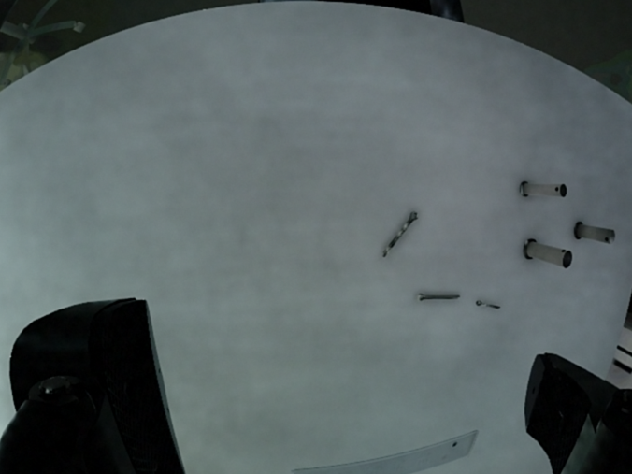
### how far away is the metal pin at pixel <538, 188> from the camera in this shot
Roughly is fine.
25 centimetres.

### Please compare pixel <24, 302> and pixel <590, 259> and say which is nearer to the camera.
Pixel <24, 302>.

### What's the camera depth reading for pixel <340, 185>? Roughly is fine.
26 centimetres.

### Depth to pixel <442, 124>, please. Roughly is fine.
26 centimetres.

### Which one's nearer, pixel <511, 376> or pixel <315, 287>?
Pixel <315, 287>.

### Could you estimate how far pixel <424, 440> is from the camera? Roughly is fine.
32 centimetres.

